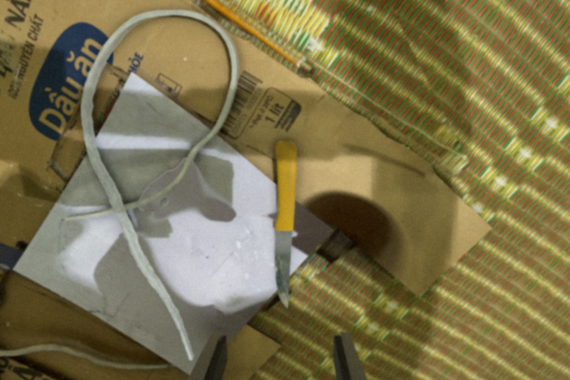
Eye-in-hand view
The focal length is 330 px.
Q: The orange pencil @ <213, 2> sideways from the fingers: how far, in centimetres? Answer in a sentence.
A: For the fingers to line up with the orange pencil @ <213, 2>, the hand should shift 6.9 cm left.
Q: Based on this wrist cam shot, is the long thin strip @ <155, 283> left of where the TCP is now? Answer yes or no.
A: yes
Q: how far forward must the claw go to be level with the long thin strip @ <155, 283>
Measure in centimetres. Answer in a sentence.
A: The forward offset of the long thin strip @ <155, 283> from the gripper's fingertips along the gripper's pointing direction is 20.2 cm.
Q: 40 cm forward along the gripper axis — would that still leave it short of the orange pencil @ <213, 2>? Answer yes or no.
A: no
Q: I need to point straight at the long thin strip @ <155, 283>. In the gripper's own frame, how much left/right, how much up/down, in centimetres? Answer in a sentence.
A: To center the long thin strip @ <155, 283> on the tool axis, the gripper moves 14.5 cm left and 6.7 cm down.
